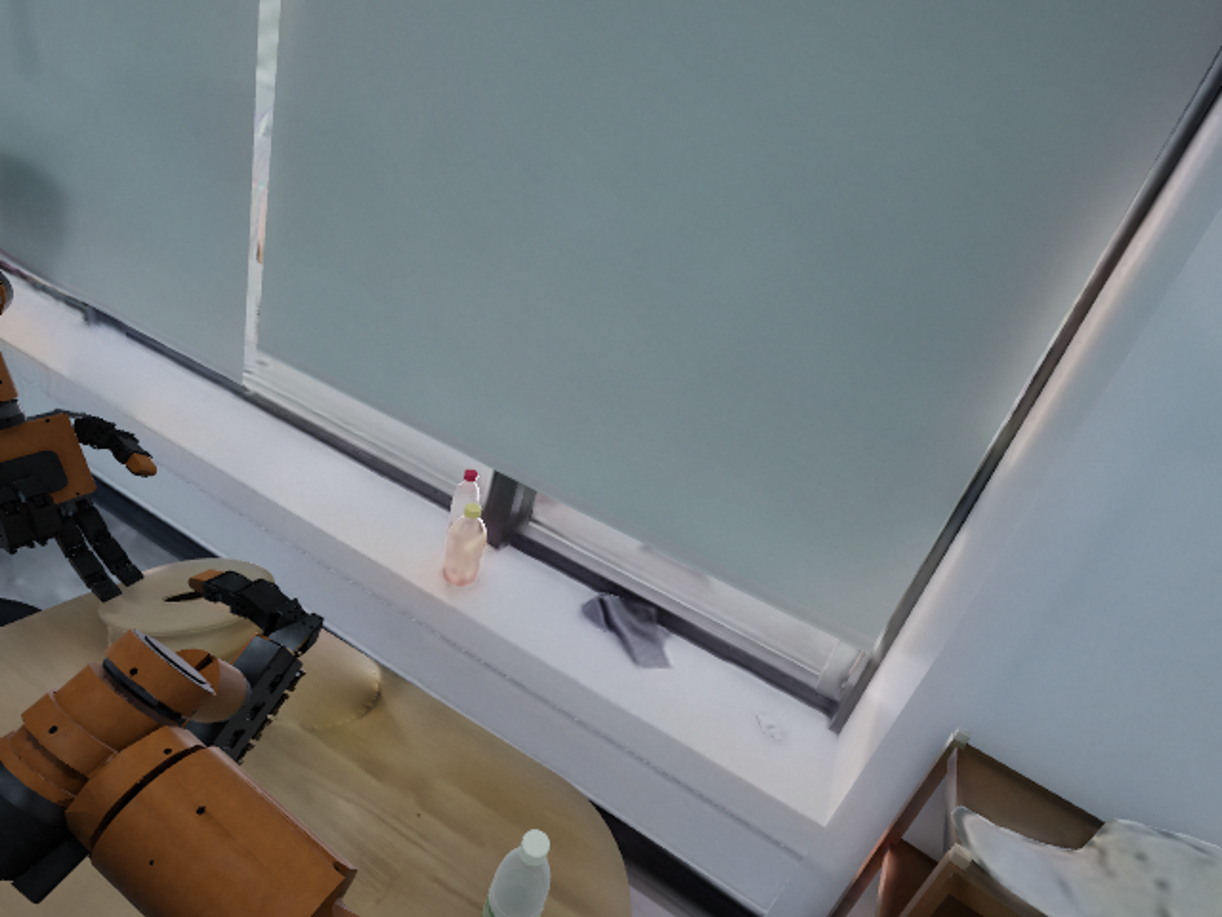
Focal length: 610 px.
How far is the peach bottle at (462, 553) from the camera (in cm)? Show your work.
True size: about 20.1 cm
Opposite edges: (455, 586), (475, 504)
Apparent size = sqrt((475 - 455)^2 + (586 - 504)^2) = 84 px
Depth = focal length * true size / apparent size = 610 * 20.1 / 84 = 146.0 cm
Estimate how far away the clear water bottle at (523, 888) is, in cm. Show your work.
True size: about 6.1 cm
Opposite edges: (492, 879), (546, 896)
Apparent size = sqrt((546 - 492)^2 + (896 - 879)^2) = 57 px
Depth = focal length * true size / apparent size = 610 * 6.1 / 57 = 65.3 cm
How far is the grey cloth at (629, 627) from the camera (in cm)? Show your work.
True size: about 24.0 cm
Opposite edges: (593, 596), (673, 664)
Apparent size = sqrt((673 - 593)^2 + (664 - 596)^2) = 105 px
Depth = focal length * true size / apparent size = 610 * 24.0 / 105 = 139.4 cm
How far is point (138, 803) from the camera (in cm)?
37.7
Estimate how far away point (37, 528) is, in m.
0.796
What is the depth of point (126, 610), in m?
0.903
